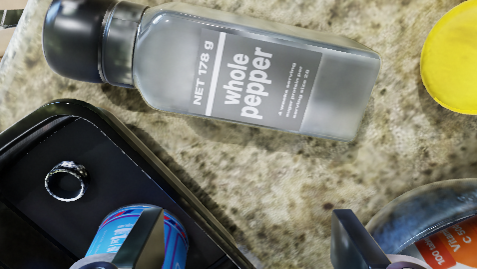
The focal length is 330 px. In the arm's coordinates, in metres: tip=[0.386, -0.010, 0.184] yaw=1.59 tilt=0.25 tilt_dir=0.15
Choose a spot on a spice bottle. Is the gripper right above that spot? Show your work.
Spice bottle: pixel (226, 54)
Spot straight below the gripper: (239, 111)
Offset right in the image ≈ -0.008 m
Offset up in the image ≈ 0.055 m
Image right, in the arm's axes = (cos(yaw), sin(yaw)) = (cos(1.59), sin(1.59)) = (-0.019, 1.000)
Image up, in the arm's axes = (-sin(yaw), cos(yaw)) = (-1.000, -0.019)
Move = offset right × image right + offset up × image up = -0.008 × (-0.019, 1.000) + 0.055 × (-1.000, -0.019) = (-0.055, -0.009) m
New position = tip + move = (0.386, -0.010) + (-0.055, -0.009) = (0.331, -0.019) m
Length of the move = √((-0.055)² + (-0.009)²) = 0.056 m
Lined up (within 0.02 m)? 0.056 ≥ 0.02, so no
